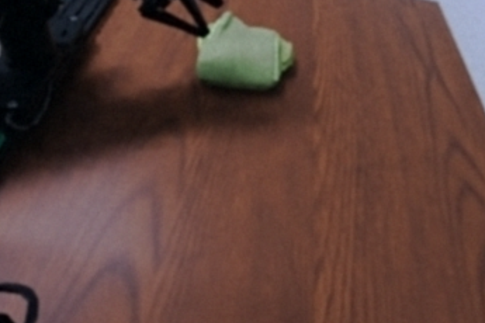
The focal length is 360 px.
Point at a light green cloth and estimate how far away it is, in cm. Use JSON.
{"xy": [229, 41], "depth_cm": 62.2}
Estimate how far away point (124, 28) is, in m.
0.64
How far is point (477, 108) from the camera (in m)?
0.70
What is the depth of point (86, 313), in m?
0.36
